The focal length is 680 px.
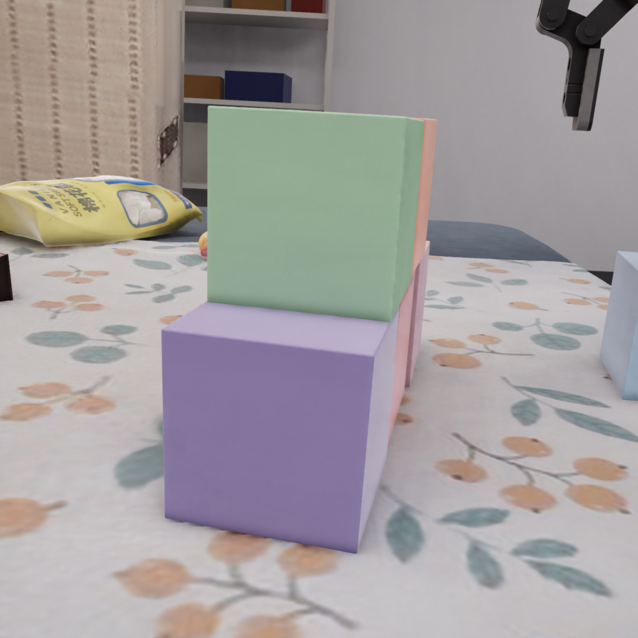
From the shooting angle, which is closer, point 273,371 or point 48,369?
point 273,371

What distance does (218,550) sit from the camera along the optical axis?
0.23 metres

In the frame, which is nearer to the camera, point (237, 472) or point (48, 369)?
point (237, 472)

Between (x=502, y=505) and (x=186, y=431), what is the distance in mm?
124

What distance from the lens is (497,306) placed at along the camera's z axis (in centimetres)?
54.7

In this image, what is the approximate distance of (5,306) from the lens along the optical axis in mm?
478

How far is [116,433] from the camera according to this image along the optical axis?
301mm

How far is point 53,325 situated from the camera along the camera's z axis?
1.449 ft

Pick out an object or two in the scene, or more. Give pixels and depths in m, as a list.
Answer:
- green cube (300, 242): 0.240 m
- purple cube (257, 378): 0.217 m

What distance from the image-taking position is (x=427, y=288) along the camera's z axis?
23.56 inches

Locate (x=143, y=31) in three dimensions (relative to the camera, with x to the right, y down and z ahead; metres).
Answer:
(-0.265, -0.434, 1.025)

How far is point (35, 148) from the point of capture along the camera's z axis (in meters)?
1.09

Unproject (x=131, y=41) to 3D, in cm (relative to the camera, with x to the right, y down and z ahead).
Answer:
(-28.5, -42.1, 103.1)

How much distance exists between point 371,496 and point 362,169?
0.382ft

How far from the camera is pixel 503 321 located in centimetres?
50.5

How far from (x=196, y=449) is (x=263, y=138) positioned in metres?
0.11

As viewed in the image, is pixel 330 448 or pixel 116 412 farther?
pixel 116 412

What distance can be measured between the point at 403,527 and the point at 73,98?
1011 millimetres
